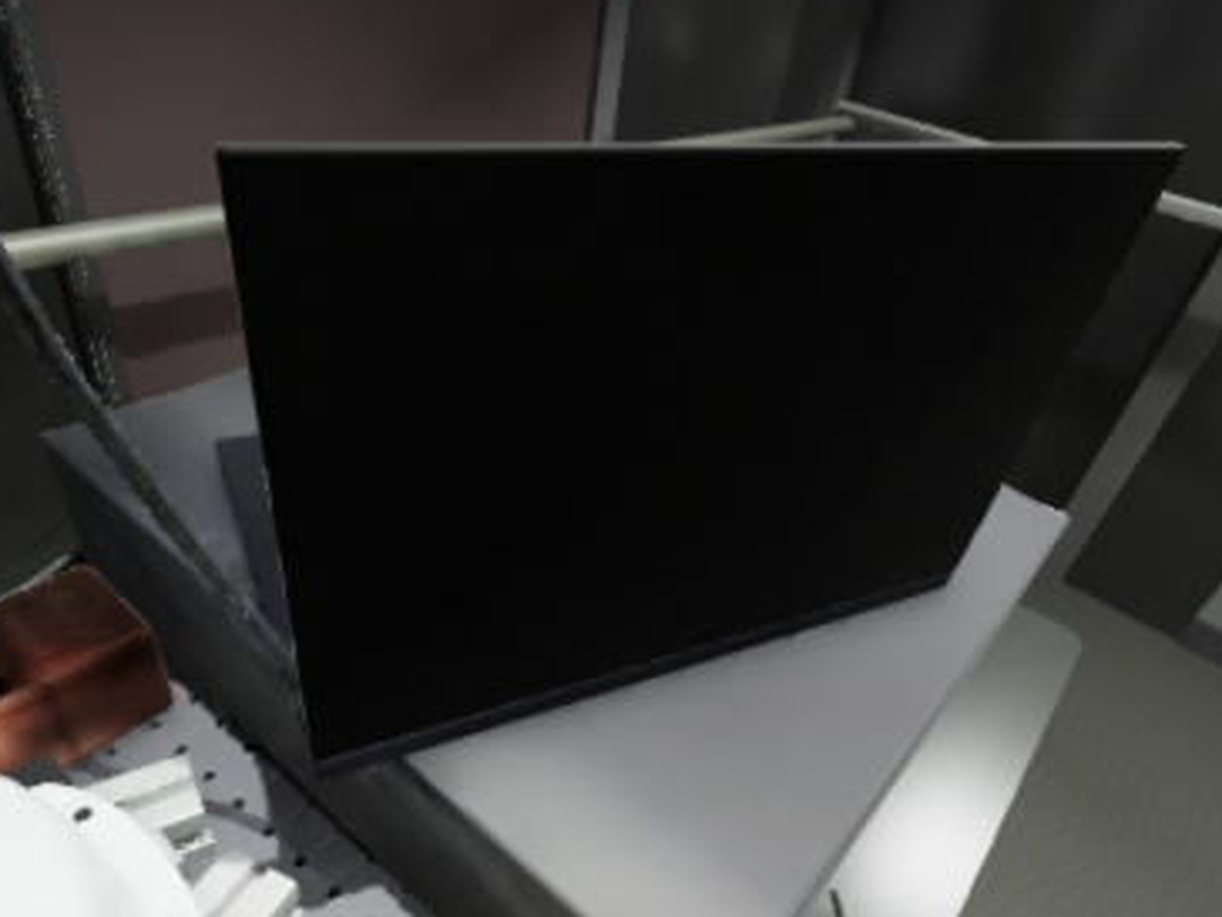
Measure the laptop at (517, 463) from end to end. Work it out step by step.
Real span ≈ 41.6 cm
Edges: (219, 463), (1013, 463)
Apparent span = 1013 − 219 = 794 px
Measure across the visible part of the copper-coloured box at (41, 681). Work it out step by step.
Real span ≈ 9.3 cm
Edges: (6, 598), (76, 762)
Apparent span = √((76 − 6)² + (762 − 598)²) = 178 px
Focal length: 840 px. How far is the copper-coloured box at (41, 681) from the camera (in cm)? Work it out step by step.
Distance = focal length × real span / apparent span = 840 × 9.3 / 178 = 43.9 cm
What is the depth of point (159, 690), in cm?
46.6
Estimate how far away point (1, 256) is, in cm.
25.4
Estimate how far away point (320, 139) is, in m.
1.195
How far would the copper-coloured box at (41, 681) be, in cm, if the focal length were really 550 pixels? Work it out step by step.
Distance = focal length × real span / apparent span = 550 × 9.3 / 178 = 28.7 cm
